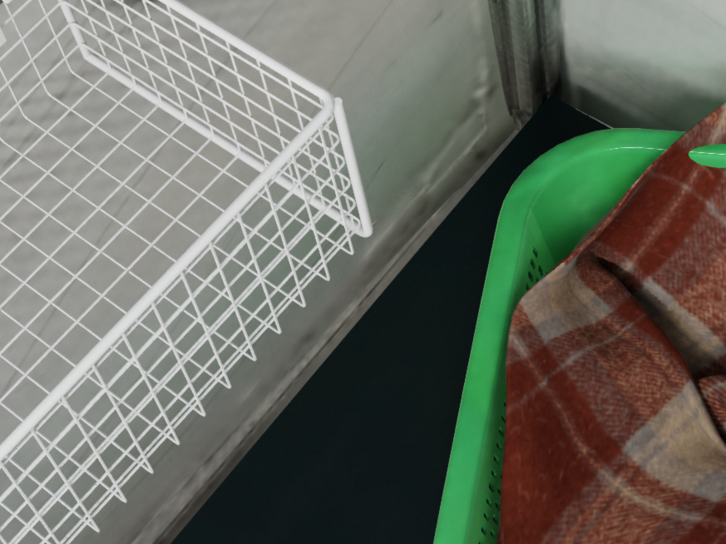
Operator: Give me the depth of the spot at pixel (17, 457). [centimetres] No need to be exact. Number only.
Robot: 85
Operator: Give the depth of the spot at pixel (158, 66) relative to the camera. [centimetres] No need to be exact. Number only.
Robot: 78
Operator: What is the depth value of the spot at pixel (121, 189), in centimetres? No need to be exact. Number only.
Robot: 80
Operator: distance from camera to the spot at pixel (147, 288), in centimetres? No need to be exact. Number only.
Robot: 86
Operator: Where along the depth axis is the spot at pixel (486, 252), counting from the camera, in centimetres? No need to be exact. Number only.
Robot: 98
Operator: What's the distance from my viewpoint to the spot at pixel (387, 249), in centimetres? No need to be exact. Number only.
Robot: 103
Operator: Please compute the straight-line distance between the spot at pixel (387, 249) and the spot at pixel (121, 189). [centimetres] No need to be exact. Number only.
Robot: 26
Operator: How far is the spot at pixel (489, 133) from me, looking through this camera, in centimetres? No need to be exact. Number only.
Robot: 106
